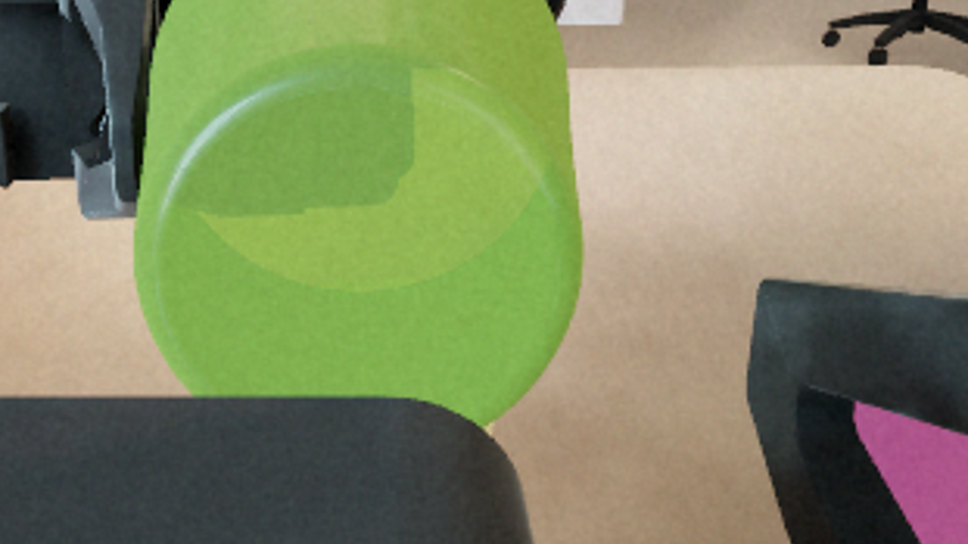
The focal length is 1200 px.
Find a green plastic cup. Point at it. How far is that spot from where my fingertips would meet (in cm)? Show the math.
Where the fingertips would meet: pixel (370, 335), depth ≈ 13.1 cm
Green plastic cup: pixel (368, 94), depth ≈ 13.8 cm
Ahead = object depth - fingertip depth = 13.8 - 13.1 = 0.7 cm
Right of the fingertips ≈ 0.0 cm
Down from the fingertips ≈ -2.7 cm
Distance = √(ahead² + right² + down²) = √(0.7² + 0.0² + (-2.7)²) = 2.8 cm
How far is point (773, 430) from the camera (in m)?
0.123
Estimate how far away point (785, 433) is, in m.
0.119
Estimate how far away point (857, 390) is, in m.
0.103
